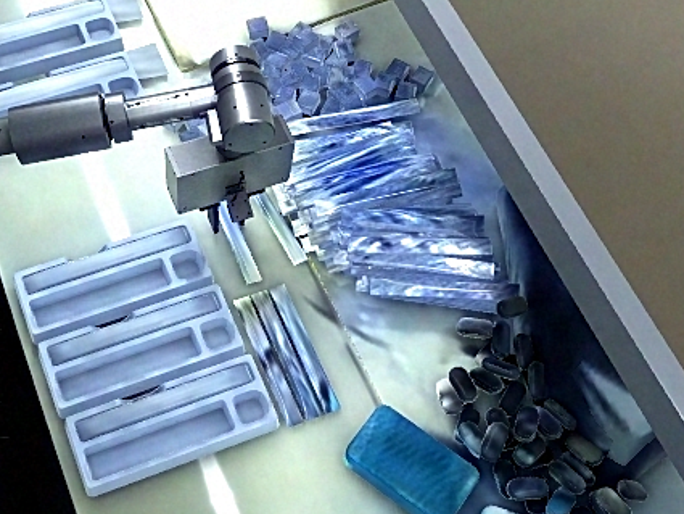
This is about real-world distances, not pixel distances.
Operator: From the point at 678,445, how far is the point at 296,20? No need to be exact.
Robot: My estimate is 3 ft.
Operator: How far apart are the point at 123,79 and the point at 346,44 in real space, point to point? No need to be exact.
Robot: approx 1 ft
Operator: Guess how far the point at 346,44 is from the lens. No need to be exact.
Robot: 4 ft or so.
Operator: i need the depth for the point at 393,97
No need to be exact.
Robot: The point at 393,97 sits about 4 ft away.
